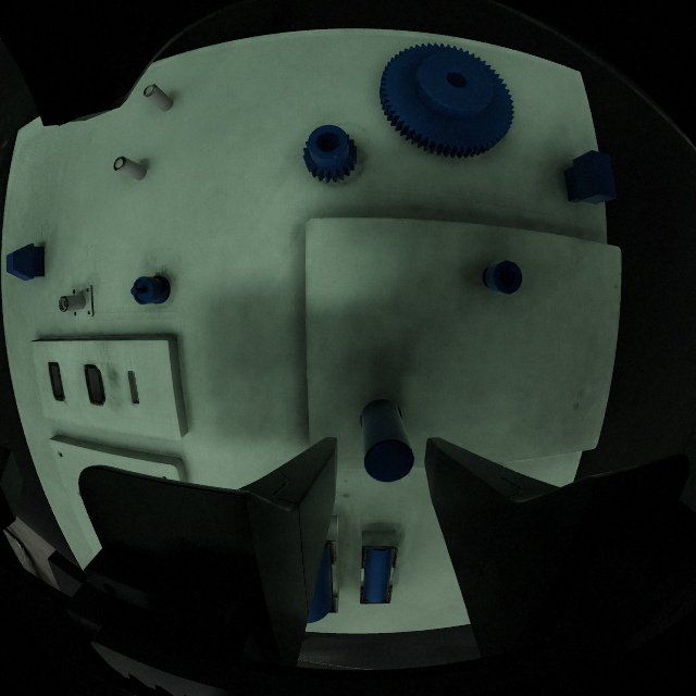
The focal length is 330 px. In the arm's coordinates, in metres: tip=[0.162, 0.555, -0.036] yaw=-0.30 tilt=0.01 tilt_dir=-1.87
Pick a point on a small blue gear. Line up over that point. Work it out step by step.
Small blue gear: at (327, 158)
Spot straight below the gripper: (374, 409)
Gap right in the image ≈ -0.021 m
Gap up in the image ≈ 0.103 m
Image right, in the arm's axes = (cos(yaw), sin(yaw)) = (cos(-0.30), sin(-0.30)) = (0.955, -0.296)
Image up, in the arm's axes = (-sin(yaw), cos(yaw)) = (0.296, 0.955)
Move = gap right · image right + gap up · image up = -0.021 · (0.955, -0.296) + 0.103 · (0.296, 0.955) = (0.010, 0.105) m
Target = tip + move = (0.162, 0.555) + (0.010, 0.105) = (0.172, 0.660) m
Distance to move = √(0.010² + 0.105²) = 0.105 m
Lined up before moving (within 0.02 m)? 0.105 ≥ 0.02, so no
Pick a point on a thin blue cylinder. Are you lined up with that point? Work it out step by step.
Thin blue cylinder: at (377, 583)
Spot straight below the gripper: (374, 409)
Gap right in the image ≈ 0.007 m
Gap up in the image ≈ -0.104 m
Image right, in the arm's axes = (cos(yaw), sin(yaw)) = (cos(-0.30), sin(-0.30)) = (0.955, -0.296)
Image up, in the arm's axes = (-sin(yaw), cos(yaw)) = (0.296, 0.955)
Move = gap right · image right + gap up · image up = 0.007 · (0.955, -0.296) + (-0.104) · (0.296, 0.955) = (-0.024, -0.101) m
Target = tip + move = (0.162, 0.555) + (-0.024, -0.101) = (0.138, 0.454) m
Distance to move = √((-0.024)² + (-0.101)²) = 0.104 m
Lined up (within 0.02 m)? 0.104 ≥ 0.02, so no
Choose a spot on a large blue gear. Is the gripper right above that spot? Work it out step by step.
Large blue gear: at (445, 88)
Spot straight below the gripper: (374, 409)
Gap right in the image ≈ 0.025 m
Gap up in the image ≈ 0.141 m
Image right, in the arm's axes = (cos(yaw), sin(yaw)) = (cos(-0.30), sin(-0.30)) = (0.955, -0.296)
Image up, in the arm's axes = (-sin(yaw), cos(yaw)) = (0.296, 0.955)
Move = gap right · image right + gap up · image up = 0.025 · (0.955, -0.296) + 0.141 · (0.296, 0.955) = (0.066, 0.127) m
Target = tip + move = (0.162, 0.555) + (0.066, 0.127) = (0.228, 0.682) m
Distance to move = √(0.066² + 0.127²) = 0.143 m
Lined up (within 0.02 m)? 0.143 ≥ 0.02, so no
